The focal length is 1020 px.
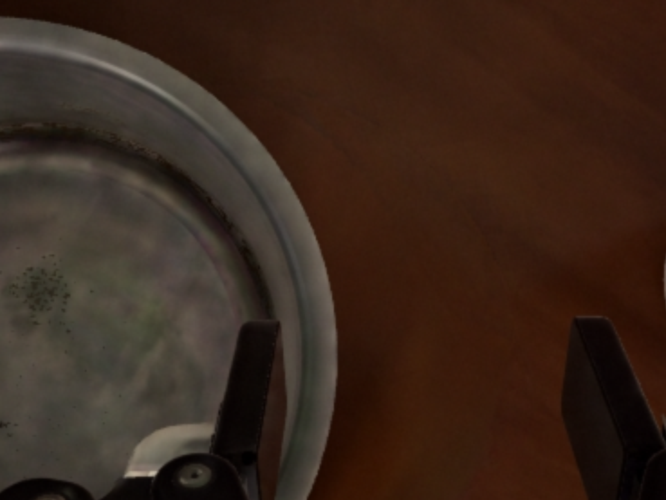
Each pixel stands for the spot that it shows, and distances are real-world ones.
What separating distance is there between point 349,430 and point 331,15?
0.131 metres

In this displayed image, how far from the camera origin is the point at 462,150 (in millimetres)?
325

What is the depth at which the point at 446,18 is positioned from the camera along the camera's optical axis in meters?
0.330

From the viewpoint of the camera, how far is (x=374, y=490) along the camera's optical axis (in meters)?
0.308

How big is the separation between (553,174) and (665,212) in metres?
0.039

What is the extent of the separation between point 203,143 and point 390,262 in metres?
0.090

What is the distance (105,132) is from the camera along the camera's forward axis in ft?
0.978

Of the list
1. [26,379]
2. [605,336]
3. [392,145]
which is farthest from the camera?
[392,145]

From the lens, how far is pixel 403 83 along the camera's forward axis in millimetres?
325

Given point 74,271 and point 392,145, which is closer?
point 74,271

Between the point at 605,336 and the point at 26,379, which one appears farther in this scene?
the point at 26,379

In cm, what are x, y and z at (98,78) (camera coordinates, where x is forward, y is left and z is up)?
(24.3, 5.6, 4.1)

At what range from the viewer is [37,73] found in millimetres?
249

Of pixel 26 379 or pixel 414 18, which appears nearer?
pixel 26 379

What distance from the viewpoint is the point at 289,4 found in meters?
0.324

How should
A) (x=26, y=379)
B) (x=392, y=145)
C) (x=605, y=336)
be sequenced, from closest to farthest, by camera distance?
(x=605, y=336) < (x=26, y=379) < (x=392, y=145)

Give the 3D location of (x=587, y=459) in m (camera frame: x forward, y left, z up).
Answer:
(0.165, -0.041, -0.034)

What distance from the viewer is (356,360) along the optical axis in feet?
1.024

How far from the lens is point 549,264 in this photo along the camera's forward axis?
32.3 centimetres

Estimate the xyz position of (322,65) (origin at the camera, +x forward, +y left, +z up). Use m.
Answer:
(0.323, 0.003, 0.059)

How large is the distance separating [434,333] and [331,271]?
3.7cm

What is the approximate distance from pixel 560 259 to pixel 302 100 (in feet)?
0.317
